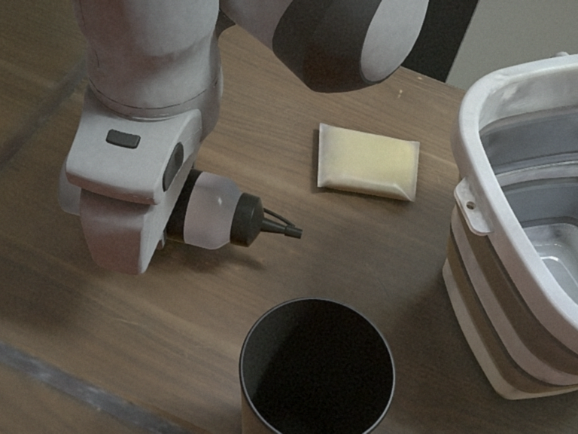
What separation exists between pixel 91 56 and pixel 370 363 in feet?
0.850

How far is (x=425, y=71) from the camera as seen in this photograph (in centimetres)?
105.4

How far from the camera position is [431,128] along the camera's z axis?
72.6 cm

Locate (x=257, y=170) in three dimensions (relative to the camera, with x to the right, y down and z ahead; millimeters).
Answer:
(-32, -46, 671)

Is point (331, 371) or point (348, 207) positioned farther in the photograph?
point (348, 207)

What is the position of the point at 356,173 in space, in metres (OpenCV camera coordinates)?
(0.065, -0.042, 0.656)

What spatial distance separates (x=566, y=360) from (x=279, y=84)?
42.8cm

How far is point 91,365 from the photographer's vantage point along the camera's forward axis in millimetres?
544

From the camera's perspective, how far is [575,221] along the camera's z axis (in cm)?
63.3

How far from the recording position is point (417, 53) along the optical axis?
3.391ft

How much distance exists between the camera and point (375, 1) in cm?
36.9

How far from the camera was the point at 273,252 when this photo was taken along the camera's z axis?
0.621m

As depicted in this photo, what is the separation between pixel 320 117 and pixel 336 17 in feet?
1.148

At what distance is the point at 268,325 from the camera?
1.355 ft

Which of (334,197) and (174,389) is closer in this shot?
(174,389)

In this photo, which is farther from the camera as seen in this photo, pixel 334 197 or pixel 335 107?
pixel 335 107

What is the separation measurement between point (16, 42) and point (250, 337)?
0.510 m

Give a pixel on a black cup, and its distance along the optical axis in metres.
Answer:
(299, 371), 0.491 metres
